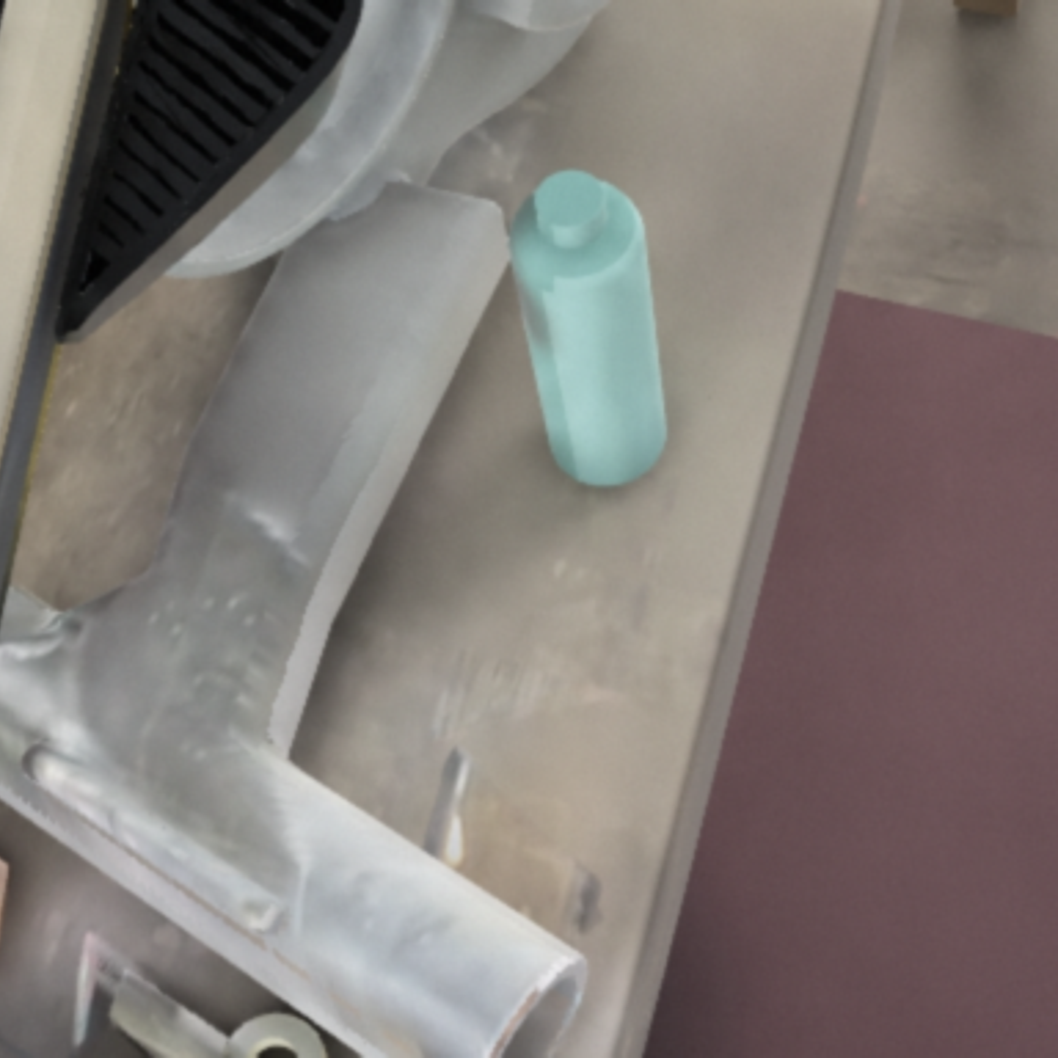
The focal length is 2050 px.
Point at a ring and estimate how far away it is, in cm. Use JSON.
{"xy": [298, 1040], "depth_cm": 54.0}
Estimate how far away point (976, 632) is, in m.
1.102
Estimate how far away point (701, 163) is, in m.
0.679
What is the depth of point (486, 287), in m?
0.638
